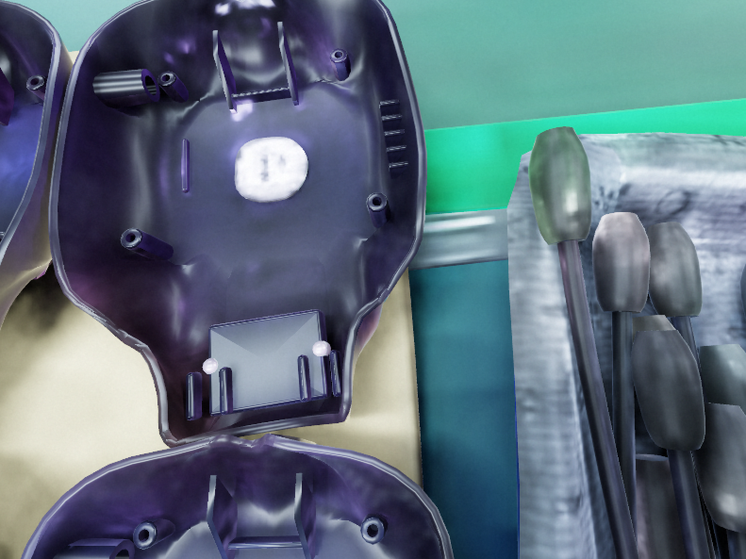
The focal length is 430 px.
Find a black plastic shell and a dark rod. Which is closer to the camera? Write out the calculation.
Black plastic shell: at (290, 106), depth ≈ 13.9 cm
Dark rod: at (729, 506), depth ≈ 9.7 cm
Comparison: 9.7 < 13.9
Closer: dark rod
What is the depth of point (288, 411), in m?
0.106
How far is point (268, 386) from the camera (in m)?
0.103
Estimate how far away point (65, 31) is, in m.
0.201
